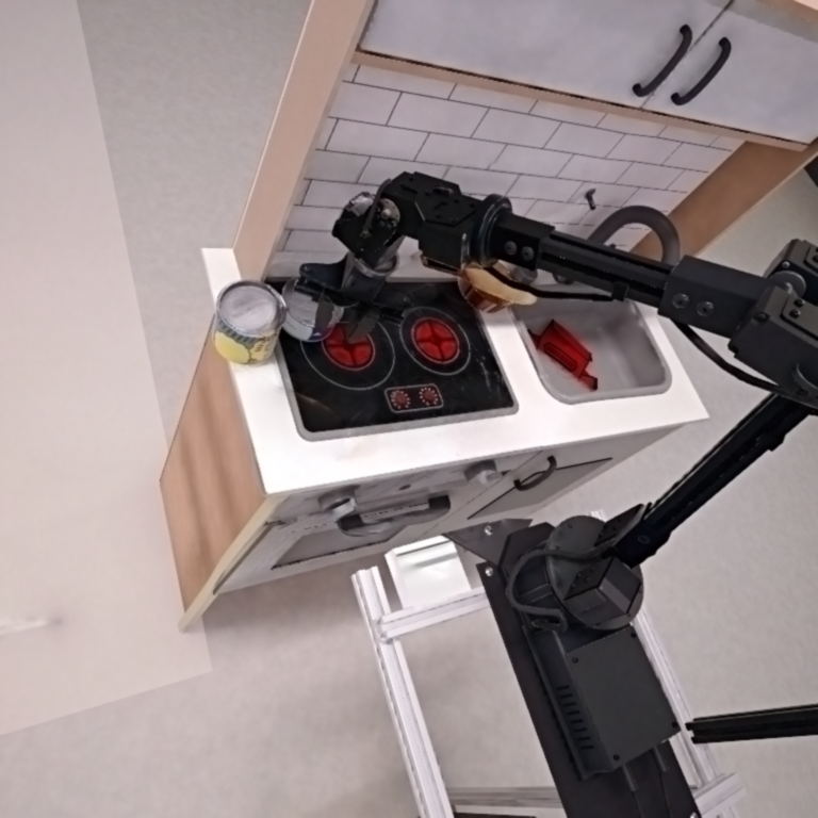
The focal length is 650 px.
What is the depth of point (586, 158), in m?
0.753
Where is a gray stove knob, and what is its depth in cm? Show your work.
Position in the image: (329, 503)
Edges: (321, 511), (355, 494)
Apparent span = sqrt((355 - 321)^2 + (511 - 494)^2) = 38 px
True span: about 3.9 cm
Distance from the camera = focal length * true span / apparent span = 650 * 3.9 / 38 = 66.7 cm
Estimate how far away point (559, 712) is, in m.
0.575
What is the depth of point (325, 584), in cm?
128.1
